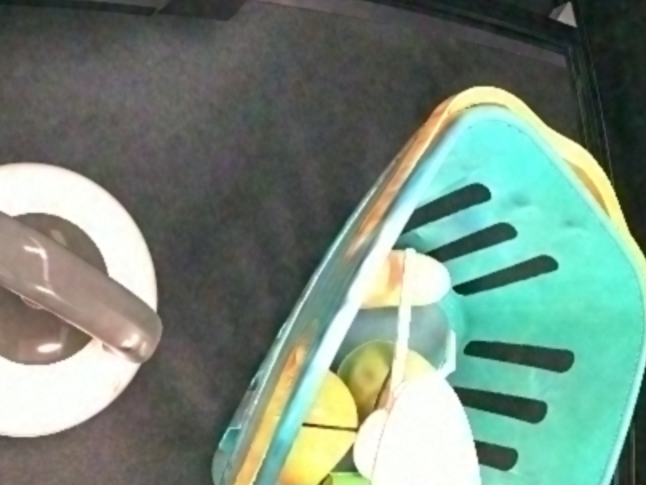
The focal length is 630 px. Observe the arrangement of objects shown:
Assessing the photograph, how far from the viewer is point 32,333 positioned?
8.05 inches

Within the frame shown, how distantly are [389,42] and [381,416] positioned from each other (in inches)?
9.72

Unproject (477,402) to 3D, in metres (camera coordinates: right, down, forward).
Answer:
(0.105, 0.108, 0.410)

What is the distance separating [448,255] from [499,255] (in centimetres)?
6.2

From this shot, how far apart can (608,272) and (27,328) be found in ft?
0.952

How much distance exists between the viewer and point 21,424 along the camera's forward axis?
0.739 feet

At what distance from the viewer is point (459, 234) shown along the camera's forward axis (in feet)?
1.165

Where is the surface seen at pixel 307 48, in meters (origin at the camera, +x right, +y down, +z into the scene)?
(-0.009, -0.120, 0.378)

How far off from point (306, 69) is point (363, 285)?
199mm

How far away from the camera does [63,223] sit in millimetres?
219

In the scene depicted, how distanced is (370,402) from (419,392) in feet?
0.514

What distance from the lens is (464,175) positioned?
0.318 m

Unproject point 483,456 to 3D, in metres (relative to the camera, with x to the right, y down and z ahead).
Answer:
(0.112, 0.146, 0.408)

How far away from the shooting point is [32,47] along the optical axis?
292 millimetres

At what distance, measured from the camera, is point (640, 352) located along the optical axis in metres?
0.311

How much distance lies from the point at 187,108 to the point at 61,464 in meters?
0.195

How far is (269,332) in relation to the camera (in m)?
0.339

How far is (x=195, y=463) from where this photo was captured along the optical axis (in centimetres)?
30.6
